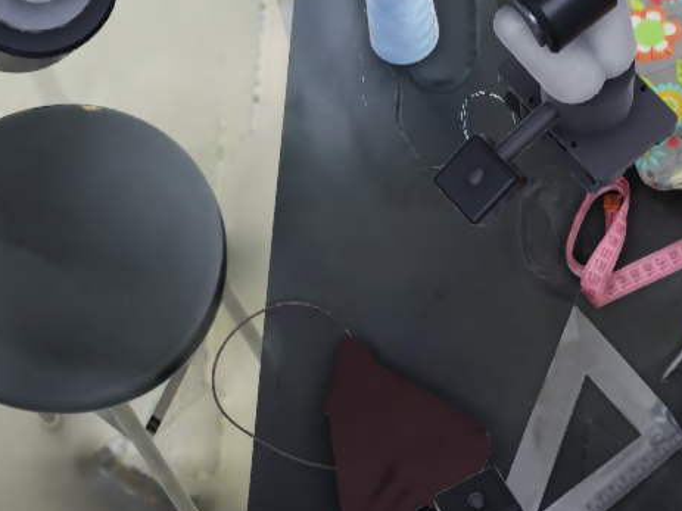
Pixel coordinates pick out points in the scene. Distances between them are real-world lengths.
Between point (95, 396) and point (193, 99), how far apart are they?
2.648 feet

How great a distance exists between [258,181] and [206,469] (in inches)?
14.04

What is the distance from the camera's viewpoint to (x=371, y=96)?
150.5 cm

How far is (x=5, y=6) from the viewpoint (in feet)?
3.358

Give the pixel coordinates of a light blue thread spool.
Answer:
(395,12)

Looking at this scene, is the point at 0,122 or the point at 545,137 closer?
the point at 545,137

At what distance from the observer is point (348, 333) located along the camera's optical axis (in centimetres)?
144.2

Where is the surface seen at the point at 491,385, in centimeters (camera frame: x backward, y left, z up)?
(-142.0, -10.3, -8.9)

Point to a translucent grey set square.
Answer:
[579,361]

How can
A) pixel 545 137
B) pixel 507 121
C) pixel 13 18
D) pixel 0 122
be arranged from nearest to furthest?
1. pixel 13 18
2. pixel 545 137
3. pixel 507 121
4. pixel 0 122

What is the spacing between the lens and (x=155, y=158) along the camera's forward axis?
6.150 ft

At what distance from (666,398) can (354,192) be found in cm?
26.7

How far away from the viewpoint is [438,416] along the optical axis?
1.371 metres

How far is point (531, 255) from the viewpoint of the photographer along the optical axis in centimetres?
145.0

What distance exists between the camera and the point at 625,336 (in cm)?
142.3

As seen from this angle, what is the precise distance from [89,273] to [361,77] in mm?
430

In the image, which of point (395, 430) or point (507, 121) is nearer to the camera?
point (395, 430)

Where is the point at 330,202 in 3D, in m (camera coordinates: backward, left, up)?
(-1.480, 0.007, 0.038)

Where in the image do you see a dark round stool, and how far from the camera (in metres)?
(11,301), 1.839 metres

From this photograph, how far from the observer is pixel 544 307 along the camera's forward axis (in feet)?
4.711
